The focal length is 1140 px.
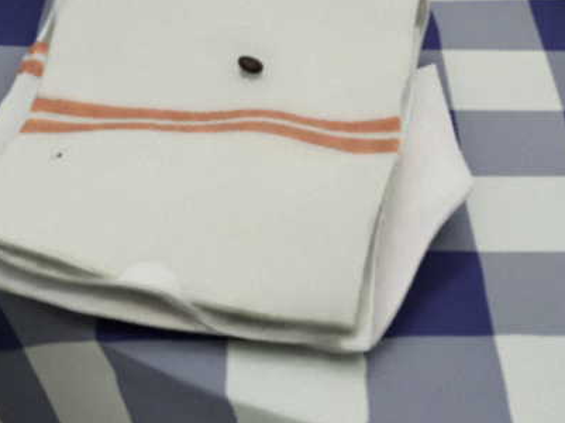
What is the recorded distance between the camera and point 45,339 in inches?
15.25

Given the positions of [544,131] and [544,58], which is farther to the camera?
[544,58]

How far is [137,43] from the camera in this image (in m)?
0.442

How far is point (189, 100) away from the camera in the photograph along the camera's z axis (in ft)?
1.398

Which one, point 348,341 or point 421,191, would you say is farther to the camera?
point 421,191

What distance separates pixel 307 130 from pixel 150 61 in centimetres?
7.7

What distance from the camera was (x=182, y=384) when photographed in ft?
1.179

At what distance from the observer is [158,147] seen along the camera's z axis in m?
0.389

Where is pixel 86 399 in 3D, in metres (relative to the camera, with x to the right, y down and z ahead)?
(-0.067, 0.064, 0.389)

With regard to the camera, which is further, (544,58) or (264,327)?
(544,58)

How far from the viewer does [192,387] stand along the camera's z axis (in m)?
0.358

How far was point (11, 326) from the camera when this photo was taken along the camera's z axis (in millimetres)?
398

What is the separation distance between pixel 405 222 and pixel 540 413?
7.5 cm

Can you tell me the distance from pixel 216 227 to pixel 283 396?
59mm

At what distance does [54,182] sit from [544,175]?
0.600ft

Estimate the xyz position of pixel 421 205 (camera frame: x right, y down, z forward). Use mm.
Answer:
(46, -2, 381)

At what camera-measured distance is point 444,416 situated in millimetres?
349
